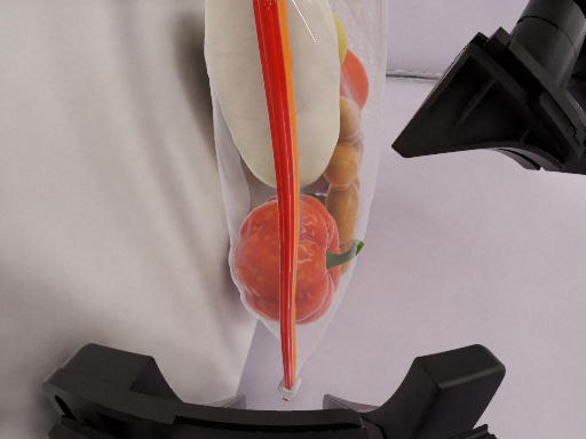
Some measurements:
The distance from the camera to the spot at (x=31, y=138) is 37 mm.
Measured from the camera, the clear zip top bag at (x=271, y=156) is 79 mm away.
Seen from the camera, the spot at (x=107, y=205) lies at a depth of 64 mm.
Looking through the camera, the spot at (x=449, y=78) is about 122 mm away.
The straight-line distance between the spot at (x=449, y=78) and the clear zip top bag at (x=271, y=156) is 123 mm.
